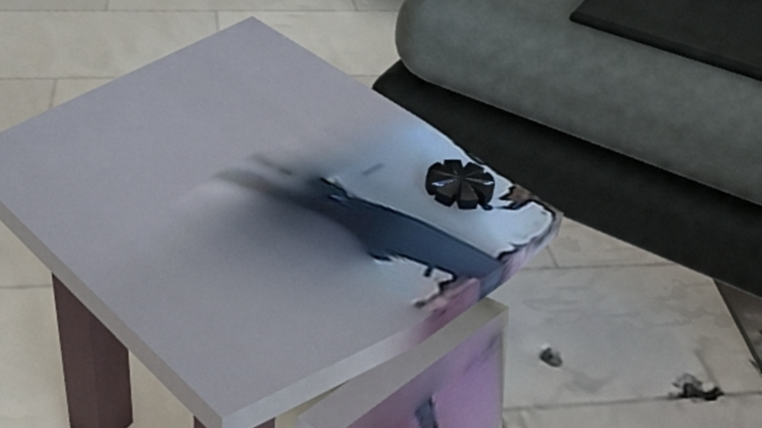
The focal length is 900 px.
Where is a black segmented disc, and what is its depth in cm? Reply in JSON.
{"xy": [462, 182], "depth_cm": 44.4}
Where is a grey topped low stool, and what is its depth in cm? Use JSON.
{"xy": [254, 254], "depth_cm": 40.4}
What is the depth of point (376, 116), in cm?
50.8
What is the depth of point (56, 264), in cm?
40.1
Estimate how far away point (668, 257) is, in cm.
68.0
